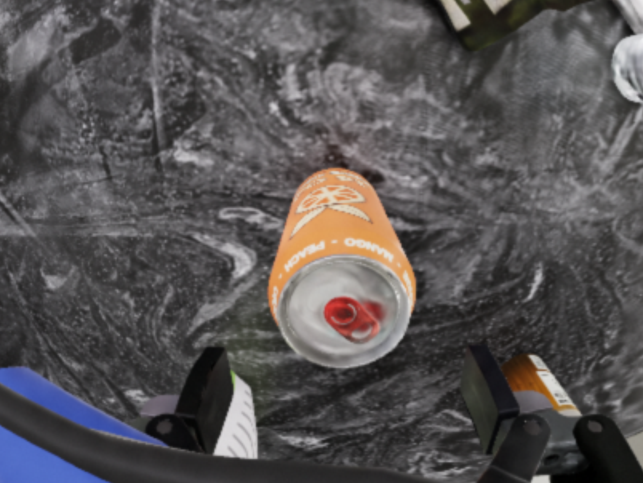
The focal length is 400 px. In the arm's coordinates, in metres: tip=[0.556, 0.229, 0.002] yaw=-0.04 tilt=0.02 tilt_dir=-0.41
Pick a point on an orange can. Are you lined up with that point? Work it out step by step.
Orange can: at (341, 279)
Spot straight below the gripper: (345, 335)
Error right in the image ≈ -0.002 m
Error up in the image ≈ 0.026 m
Image right, in the arm's axes = (cos(yaw), sin(yaw)) = (cos(-0.04), sin(-0.04)) = (0.999, -0.040)
Image up, in the arm's axes = (-sin(yaw), cos(yaw)) = (0.040, 0.999)
Move = error right × image right + error up × image up = -0.002 × (0.999, -0.040) + 0.026 × (0.040, 0.999) = (-0.001, 0.026) m
Goal = tip + move = (0.556, 0.229) + (-0.001, 0.026) = (0.555, 0.255) m
Length of the move = √((-0.001)² + 0.026²) = 0.026 m
Lined up (within 0.02 m)? 0.026 ≥ 0.02, so no
